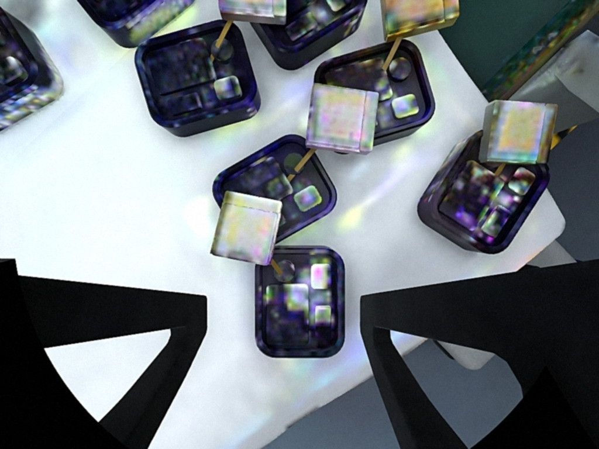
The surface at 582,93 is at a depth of 688 millimetres.
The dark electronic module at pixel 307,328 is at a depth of 97 millimetres.
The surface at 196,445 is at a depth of 109 millimetres.
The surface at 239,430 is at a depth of 109 millimetres.
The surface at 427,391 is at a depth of 852 millimetres.
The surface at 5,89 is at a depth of 97 millimetres.
